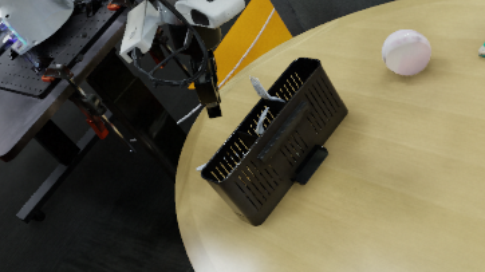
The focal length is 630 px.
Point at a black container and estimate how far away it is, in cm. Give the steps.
Pixel: (292, 121)
Edges: (222, 199), (326, 73)
Span in the image = √((326 − 222)² + (199 − 73)²) = 163 px
Actual span ≈ 25.9 cm
Depth = focal length × actual span / span in the image = 630 × 25.9 / 163 = 100.1 cm
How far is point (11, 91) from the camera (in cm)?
138.3
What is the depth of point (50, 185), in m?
2.427
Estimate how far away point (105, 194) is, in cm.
229.5
